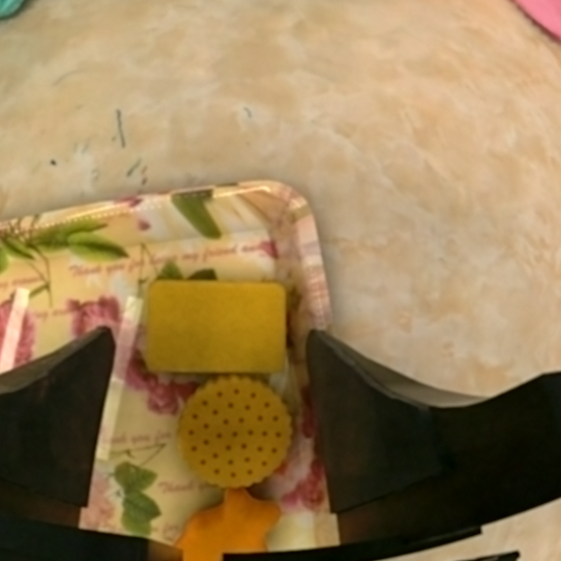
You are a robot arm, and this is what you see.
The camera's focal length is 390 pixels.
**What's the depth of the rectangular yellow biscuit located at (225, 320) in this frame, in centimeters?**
15.3 centimeters or so.

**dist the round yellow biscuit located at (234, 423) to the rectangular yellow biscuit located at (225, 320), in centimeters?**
They're about 4.2 centimeters apart.

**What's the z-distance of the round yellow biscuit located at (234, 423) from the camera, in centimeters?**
Maybe 14.6 centimeters.

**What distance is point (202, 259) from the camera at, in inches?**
Estimated at 6.6 inches.

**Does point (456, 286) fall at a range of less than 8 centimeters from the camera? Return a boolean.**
false

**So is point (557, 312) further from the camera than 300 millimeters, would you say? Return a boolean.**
false

